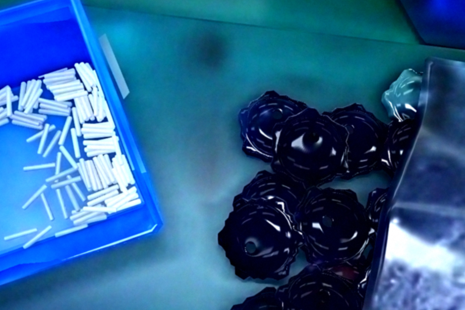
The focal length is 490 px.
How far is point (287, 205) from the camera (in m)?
0.267
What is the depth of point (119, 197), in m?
0.279
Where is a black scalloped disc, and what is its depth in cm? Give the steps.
Pixel: (303, 162)
Opposite edges: (271, 168), (347, 131)
Apparent span = sqrt((347 - 271)^2 + (168 - 131)^2) = 85 px
Physical span: about 5.0 cm
Distance = focal length * physical span / apparent span = 490 * 5.0 / 85 = 28.8 cm
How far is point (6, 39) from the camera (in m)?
0.264
